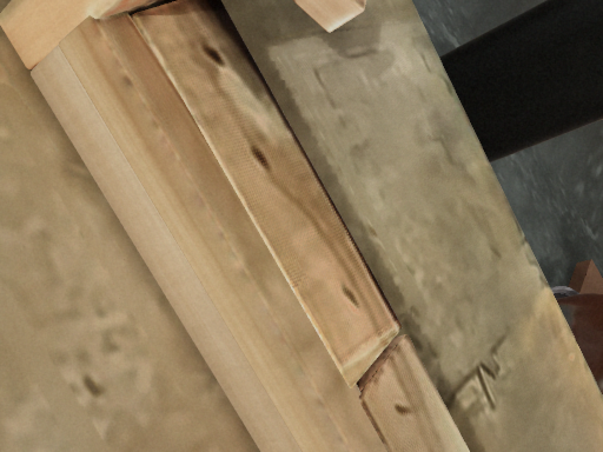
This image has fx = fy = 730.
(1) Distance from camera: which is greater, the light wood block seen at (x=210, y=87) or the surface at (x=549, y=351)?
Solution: surface at (x=549, y=351)
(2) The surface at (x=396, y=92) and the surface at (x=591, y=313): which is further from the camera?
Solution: surface at (x=591, y=313)
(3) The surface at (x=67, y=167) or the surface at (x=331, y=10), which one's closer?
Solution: surface at (x=67, y=167)
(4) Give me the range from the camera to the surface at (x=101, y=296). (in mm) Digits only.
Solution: 272
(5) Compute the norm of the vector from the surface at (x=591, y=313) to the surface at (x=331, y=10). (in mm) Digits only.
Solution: 875
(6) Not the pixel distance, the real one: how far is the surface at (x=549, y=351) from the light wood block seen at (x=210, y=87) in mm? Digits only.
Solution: 329
